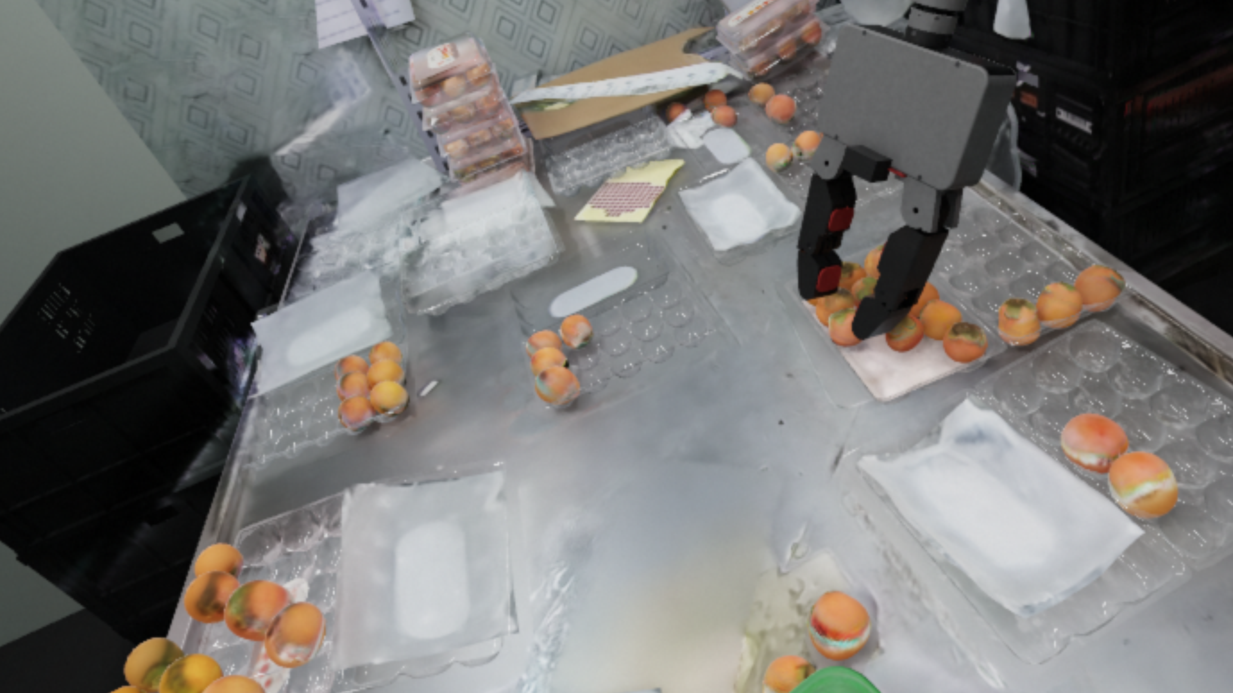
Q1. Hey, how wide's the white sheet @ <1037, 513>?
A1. roughly 0.184 m

